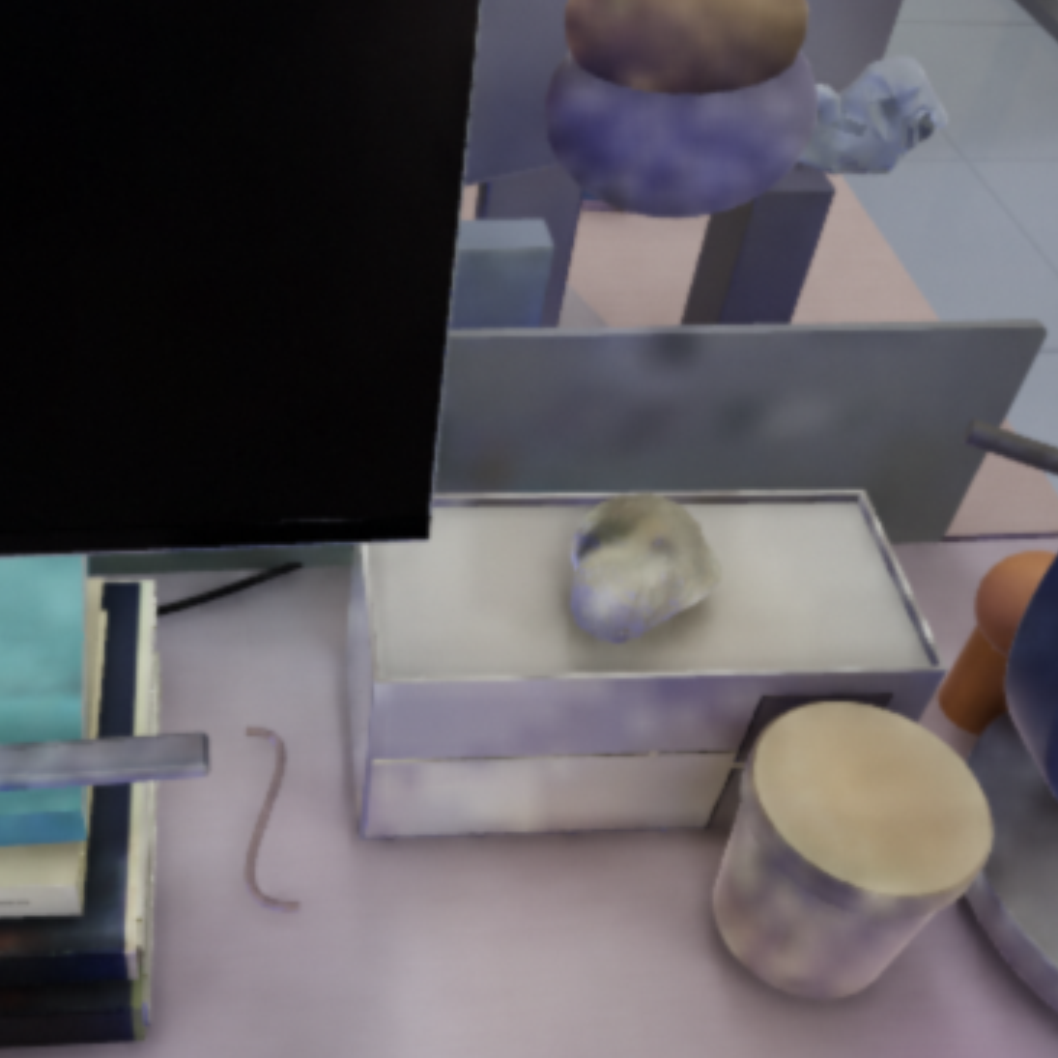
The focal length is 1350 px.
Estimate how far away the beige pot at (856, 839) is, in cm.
58.6
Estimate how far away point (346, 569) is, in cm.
76.7
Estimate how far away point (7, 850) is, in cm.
54.4
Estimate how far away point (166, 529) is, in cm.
50.8
